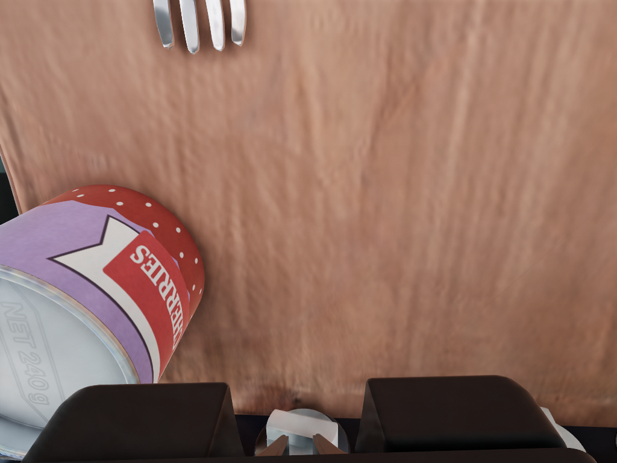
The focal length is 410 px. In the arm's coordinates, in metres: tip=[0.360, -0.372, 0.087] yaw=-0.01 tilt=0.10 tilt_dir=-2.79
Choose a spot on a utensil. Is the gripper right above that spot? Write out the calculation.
Utensil: at (190, 25)
Spot straight below the gripper: (306, 389)
Gap right in the picture ≈ -0.031 m
Gap up in the picture ≈ 0.139 m
Picture right, in the arm's axes = (cos(yaw), sin(yaw)) = (cos(-0.01), sin(-0.01)) = (1.000, -0.010)
Picture up, in the arm's axes = (-sin(yaw), cos(yaw)) = (0.010, 1.000)
Move = gap right · picture right + gap up · picture up = -0.031 · (1.000, -0.010) + 0.139 · (0.010, 1.000) = (-0.030, 0.139) m
Goal = tip + move = (0.360, -0.372) + (-0.030, 0.139) = (0.330, -0.233) m
Length of the move = √((-0.030)² + 0.139²) = 0.142 m
Lined up (within 0.02 m)? 0.142 ≥ 0.02, so no
